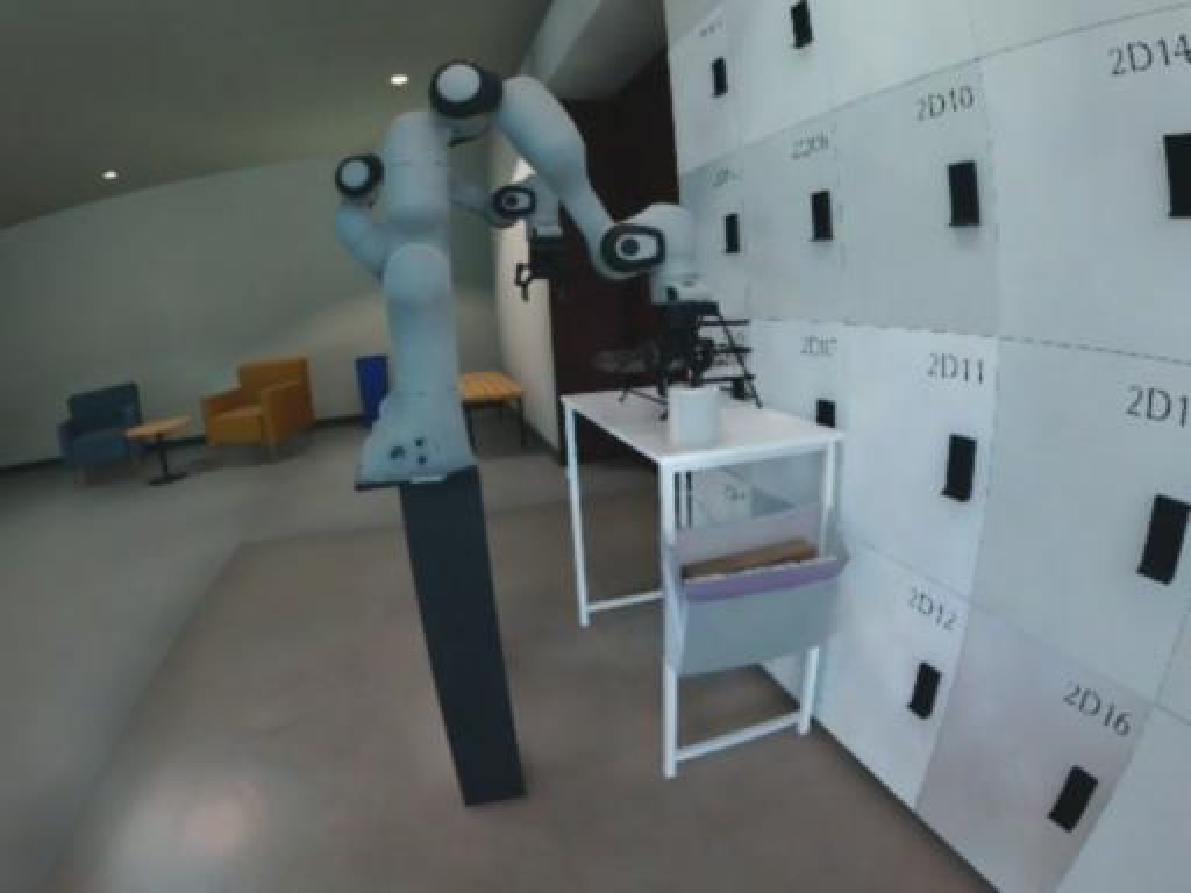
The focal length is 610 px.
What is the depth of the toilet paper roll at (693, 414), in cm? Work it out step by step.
True size ~ 10.8 cm
Endpoints: (693, 388), (693, 448)
Size in the image = 448 - 388 = 60 px
Distance = focal length * true size / size in the image = 610 * 10.8 / 60 = 109.8 cm
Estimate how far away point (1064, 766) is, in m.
0.649
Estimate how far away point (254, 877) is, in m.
0.890
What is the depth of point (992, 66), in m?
0.641
